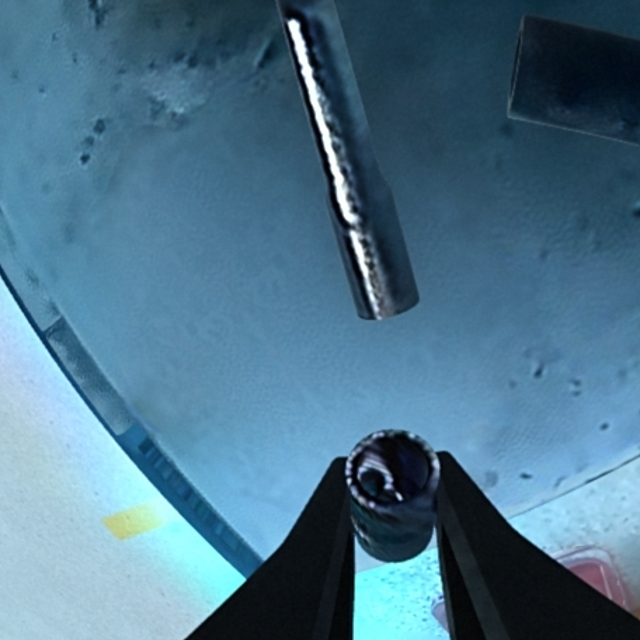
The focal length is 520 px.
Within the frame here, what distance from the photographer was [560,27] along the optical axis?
83 mm

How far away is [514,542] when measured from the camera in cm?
6.4

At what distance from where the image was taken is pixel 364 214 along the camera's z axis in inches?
4.50

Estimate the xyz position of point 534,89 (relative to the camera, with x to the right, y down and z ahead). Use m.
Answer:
(0.041, -0.045, 0.088)

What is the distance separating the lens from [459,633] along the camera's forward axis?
3.15 inches

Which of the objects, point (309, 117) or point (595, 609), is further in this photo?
point (309, 117)

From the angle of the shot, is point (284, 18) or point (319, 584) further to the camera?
point (284, 18)

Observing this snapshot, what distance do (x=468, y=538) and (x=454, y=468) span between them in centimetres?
2.5

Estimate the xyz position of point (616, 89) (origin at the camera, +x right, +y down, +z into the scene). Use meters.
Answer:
(0.057, -0.044, 0.081)

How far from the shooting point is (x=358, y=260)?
4.66 inches

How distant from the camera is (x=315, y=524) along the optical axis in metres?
0.076

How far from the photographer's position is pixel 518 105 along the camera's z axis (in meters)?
0.092

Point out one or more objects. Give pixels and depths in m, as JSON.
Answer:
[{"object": "small dark cylinder", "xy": [614, 80], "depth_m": 0.081}, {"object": "small shiny socket", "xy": [393, 484], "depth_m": 0.102}]

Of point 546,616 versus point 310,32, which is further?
point 310,32

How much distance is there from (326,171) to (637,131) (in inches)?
2.77

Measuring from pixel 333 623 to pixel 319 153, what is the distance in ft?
0.328

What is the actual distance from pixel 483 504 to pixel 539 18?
0.093 meters

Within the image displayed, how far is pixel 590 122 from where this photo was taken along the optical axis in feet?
0.294
